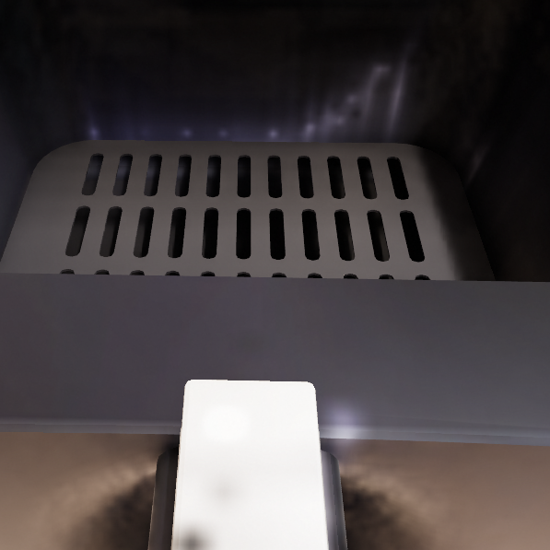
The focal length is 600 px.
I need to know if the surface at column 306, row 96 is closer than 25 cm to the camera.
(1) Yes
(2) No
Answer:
2
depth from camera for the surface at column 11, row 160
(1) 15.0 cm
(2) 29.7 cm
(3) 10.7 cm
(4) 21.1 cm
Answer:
2
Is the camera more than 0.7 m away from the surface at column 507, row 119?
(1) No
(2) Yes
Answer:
1
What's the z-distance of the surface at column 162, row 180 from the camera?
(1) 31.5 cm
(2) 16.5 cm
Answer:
1
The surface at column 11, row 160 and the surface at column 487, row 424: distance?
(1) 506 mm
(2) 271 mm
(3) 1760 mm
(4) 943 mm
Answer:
2
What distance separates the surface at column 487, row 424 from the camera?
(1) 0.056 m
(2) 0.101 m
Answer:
2
